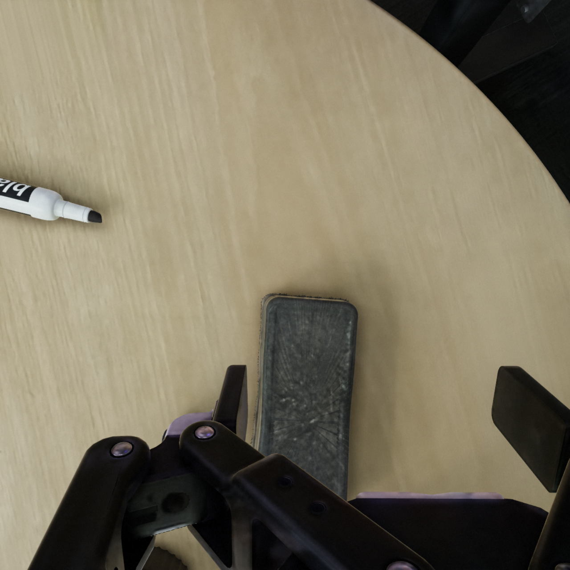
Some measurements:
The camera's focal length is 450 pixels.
Who's closer to the camera, point (123, 486) or point (227, 55)? Answer: Point (123, 486).
how far point (48, 393) from point (143, 200)
Write numbers in words. Answer: Twelve centimetres.
Which is farther from the spot the photo was taken from, point (528, 107) or point (228, 110)? Answer: Point (528, 107).
How far from the camera would you say point (48, 393) is? Write numbers in words. Answer: Twenty-six centimetres.
Could you check which is nearer to the camera, point (353, 511) or point (143, 200)? Answer: Point (353, 511).
